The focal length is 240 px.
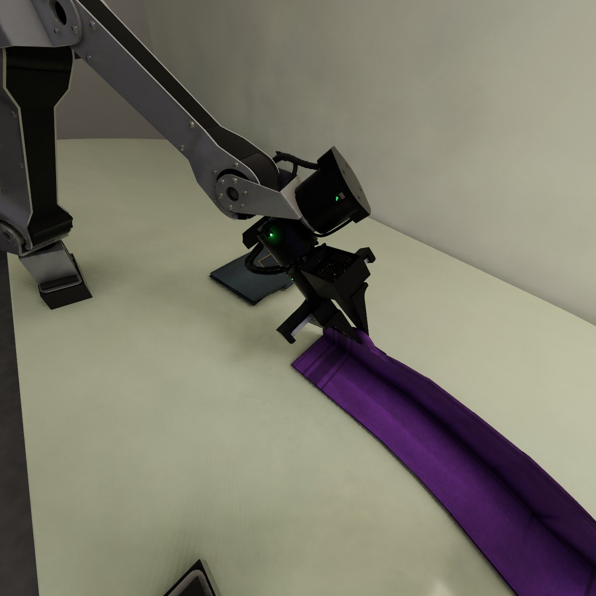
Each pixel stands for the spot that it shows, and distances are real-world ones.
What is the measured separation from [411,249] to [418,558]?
2.436 feet

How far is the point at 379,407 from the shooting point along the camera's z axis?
36.6 centimetres

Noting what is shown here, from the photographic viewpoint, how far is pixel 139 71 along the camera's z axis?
207 millimetres

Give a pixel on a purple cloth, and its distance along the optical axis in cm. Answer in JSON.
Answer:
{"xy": [502, 523], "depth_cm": 27.9}

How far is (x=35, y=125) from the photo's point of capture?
277 millimetres

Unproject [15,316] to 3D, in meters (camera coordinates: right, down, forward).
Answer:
(-0.488, 0.033, 0.416)

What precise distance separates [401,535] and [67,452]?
1.317ft

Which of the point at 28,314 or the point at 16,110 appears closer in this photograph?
the point at 16,110

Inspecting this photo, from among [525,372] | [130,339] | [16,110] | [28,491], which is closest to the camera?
[16,110]

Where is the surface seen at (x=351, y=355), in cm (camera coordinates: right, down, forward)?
(9.6, 10.3, 42.9)

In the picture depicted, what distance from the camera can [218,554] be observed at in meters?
0.241

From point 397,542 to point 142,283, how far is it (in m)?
0.593

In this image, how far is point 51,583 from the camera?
0.708 feet

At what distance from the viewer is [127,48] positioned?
0.203 meters

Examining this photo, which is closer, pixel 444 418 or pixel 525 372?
pixel 444 418

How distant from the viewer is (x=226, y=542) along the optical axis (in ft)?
0.811

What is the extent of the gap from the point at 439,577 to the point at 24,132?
2.166 feet

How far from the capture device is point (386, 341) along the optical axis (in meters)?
0.480
